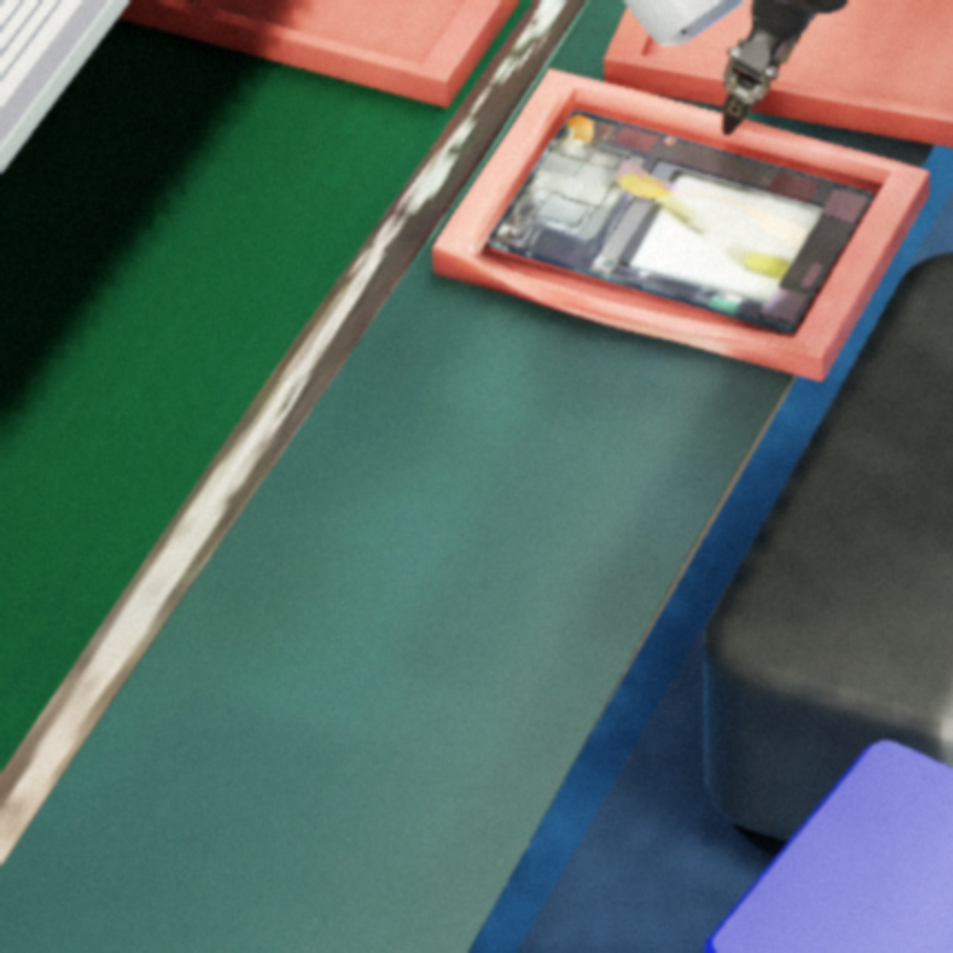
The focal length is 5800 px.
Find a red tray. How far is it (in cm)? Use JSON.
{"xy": [799, 347], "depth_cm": 443.3}
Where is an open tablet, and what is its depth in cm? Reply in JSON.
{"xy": [711, 248], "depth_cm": 452.3}
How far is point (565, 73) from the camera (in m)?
4.655
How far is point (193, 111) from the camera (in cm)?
467.1
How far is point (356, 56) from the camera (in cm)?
467.4
